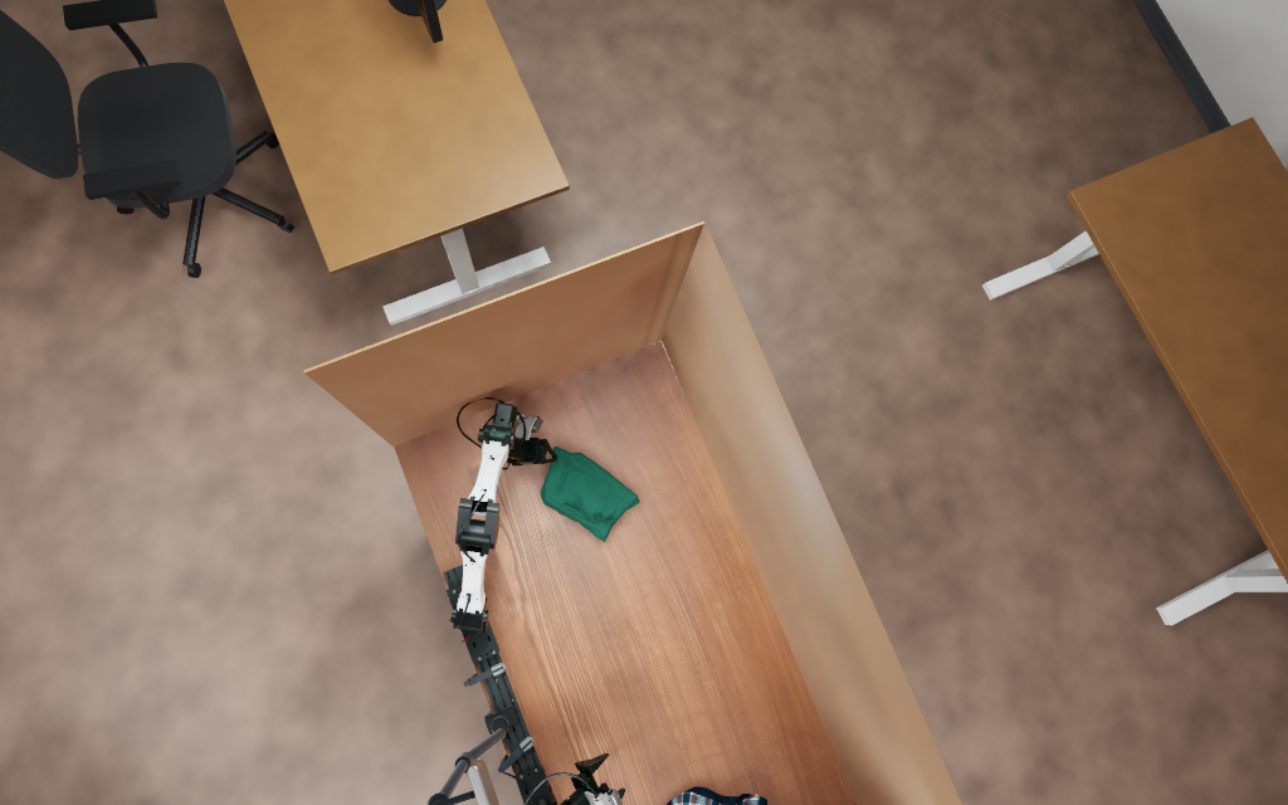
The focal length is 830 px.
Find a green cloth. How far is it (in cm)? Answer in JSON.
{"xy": [567, 493], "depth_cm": 226.4}
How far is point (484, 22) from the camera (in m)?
2.624
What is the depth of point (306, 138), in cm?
248.3
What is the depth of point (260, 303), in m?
3.110
